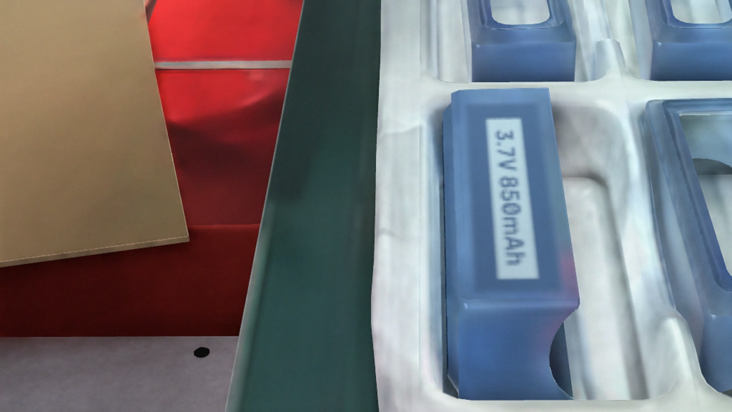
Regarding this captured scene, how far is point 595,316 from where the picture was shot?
287 mm

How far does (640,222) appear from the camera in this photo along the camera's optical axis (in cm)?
29.5

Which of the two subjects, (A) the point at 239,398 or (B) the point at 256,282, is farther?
(B) the point at 256,282

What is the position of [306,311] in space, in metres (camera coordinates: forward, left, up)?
(0.297, 0.013, -0.023)

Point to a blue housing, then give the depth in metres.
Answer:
(525, 275), 0.256 metres

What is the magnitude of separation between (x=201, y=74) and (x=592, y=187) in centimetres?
70.0

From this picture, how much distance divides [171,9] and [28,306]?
30.6 cm

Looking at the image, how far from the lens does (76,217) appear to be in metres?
0.853

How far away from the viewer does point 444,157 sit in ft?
0.966

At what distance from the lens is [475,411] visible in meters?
0.237

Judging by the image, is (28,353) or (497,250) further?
(28,353)

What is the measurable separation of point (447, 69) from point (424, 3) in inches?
0.81

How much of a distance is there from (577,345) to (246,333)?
7.0 centimetres

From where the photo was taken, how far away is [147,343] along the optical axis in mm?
812

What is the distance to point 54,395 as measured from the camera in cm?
77.8

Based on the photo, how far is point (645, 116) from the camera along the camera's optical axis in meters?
0.314

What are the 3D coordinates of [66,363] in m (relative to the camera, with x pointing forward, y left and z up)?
(0.801, 0.176, -0.093)

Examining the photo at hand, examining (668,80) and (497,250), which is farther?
(668,80)
